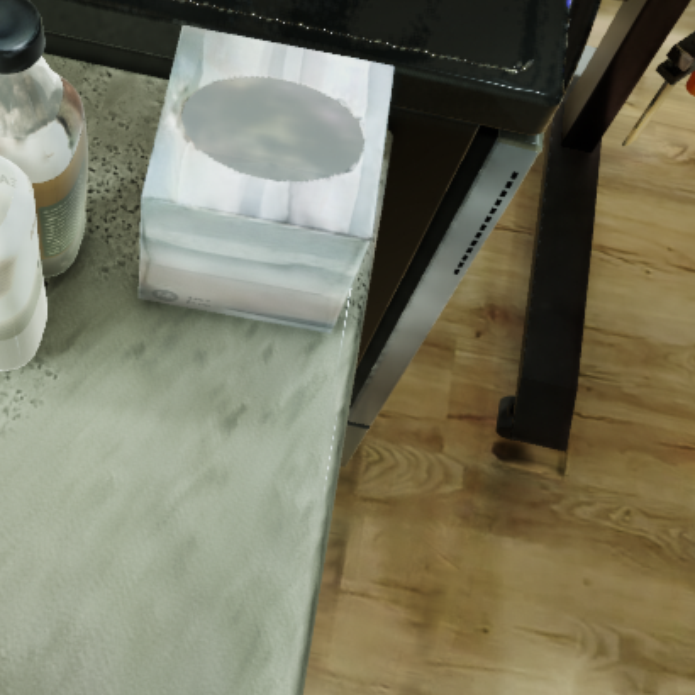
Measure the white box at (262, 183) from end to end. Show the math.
Physical size ≈ 16.3 cm
Opposite edges: (237, 316), (289, 46)
Size in the image = √((289 − 237)² + (316 − 46)²) = 275 px
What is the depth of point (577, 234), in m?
1.64
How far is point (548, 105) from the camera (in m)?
0.73
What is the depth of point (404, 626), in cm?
146.4
